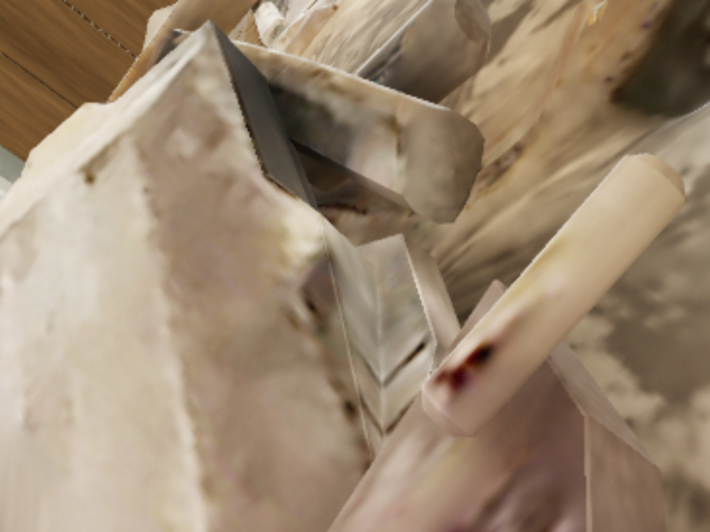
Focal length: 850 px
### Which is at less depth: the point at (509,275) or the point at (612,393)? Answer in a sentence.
It's the point at (612,393).

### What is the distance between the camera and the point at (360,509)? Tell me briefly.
Somewhere near 4.4 inches.

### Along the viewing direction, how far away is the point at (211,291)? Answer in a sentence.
I'd estimate 6.1 inches.

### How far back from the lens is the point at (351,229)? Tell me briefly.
Around 9.4 inches.

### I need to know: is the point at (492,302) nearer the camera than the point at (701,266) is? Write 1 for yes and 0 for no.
1

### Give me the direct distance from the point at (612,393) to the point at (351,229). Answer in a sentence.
That's roughly 4.4 inches.

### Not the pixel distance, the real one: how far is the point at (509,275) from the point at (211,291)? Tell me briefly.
Roughly 2.6 inches in a straight line.

